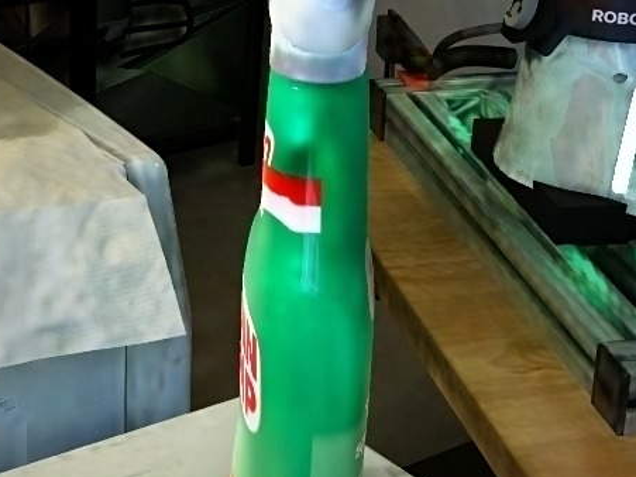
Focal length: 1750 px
**am i right that the paper towel near <57, 237> is further from camera than the green spray bottle near <313, 448>
Write 1 for yes and 0 for no.**
1

**Depth estimate for the cable near <475, 33>, please. Use cm. A rough figure will do. Don't use digits.**
One hundred thirty-nine centimetres

**distance camera the point at <278, 239>
Use cm. A rough figure will do. Don't use digits.**
Fifty-nine centimetres

**From the camera, how far is the point at <270, 175>? Use cm. A rough figure will do. Don't use digits.**
Fifty-nine centimetres

**In terms of distance from the camera, by what margin does the point at <592, 82> exceed the point at <326, 59>? Use cm. A rough figure will do. Don't use digits.**
Fifty-four centimetres

**Compute the depth of the point at <364, 85> in camera coordinates. Use cm. A rough figure will do. Don't use digits.**
Sixty centimetres

**Along the viewing direction, how far away is the point at <326, 31>? Use cm. A rough figure will do. Don't use digits.**
Fifty-seven centimetres

